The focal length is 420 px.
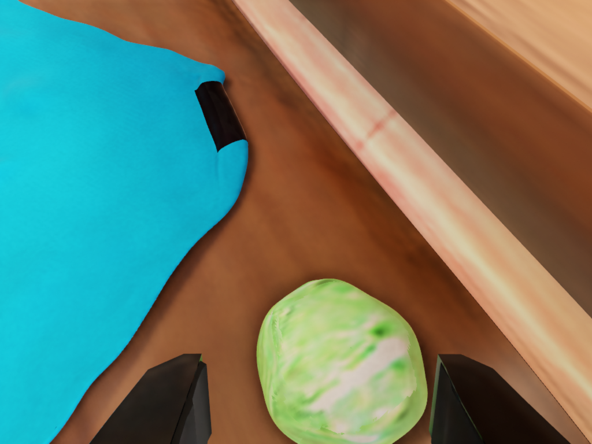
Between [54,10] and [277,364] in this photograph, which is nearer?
[277,364]

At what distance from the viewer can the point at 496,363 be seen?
0.528 feet

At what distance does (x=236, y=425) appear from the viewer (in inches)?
5.83

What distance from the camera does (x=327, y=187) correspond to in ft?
0.678

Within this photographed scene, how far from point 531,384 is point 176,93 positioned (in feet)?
0.711

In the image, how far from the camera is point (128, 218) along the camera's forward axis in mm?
191

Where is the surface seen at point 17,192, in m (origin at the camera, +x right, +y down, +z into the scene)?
(-0.131, -0.014, 0.199)

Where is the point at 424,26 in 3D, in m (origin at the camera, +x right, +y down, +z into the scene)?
(0.022, -0.033, 0.071)

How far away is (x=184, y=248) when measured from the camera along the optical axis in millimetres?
178

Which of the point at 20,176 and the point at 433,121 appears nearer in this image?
the point at 433,121

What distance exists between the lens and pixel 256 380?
0.157m

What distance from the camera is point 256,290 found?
0.578 feet

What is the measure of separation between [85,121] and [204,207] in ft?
0.295

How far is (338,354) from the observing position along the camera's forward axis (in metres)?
0.131

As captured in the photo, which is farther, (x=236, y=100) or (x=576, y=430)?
(x=236, y=100)

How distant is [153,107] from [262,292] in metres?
0.124

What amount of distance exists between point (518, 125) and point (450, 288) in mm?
128
